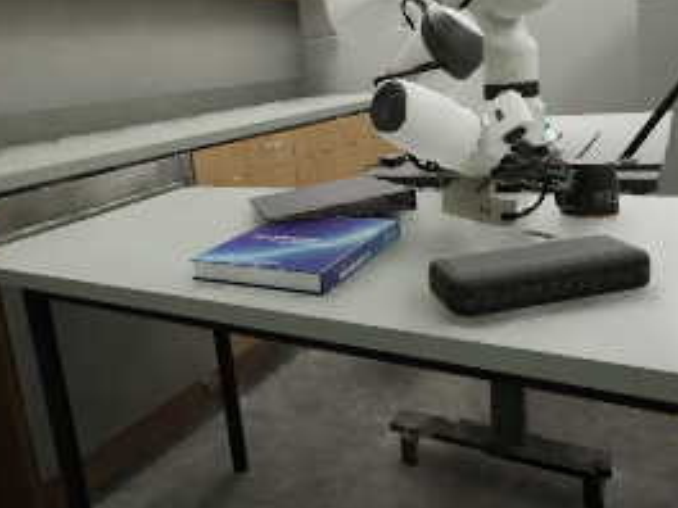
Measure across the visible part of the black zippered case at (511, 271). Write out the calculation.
Real span ≈ 23.6 cm
Edge pixels: (429, 286), (644, 249)
Apparent span = √((644 - 429)² + (286 - 249)²) = 218 px
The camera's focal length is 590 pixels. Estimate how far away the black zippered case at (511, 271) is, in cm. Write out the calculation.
Distance = focal length · real span / apparent span = 590 · 23.6 / 218 = 63.9 cm
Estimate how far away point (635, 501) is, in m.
1.31
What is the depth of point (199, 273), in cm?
81.9
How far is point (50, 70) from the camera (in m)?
1.99
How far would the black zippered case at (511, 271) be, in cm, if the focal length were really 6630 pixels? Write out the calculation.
Distance = focal length · real span / apparent span = 6630 · 23.6 / 218 = 717.7 cm
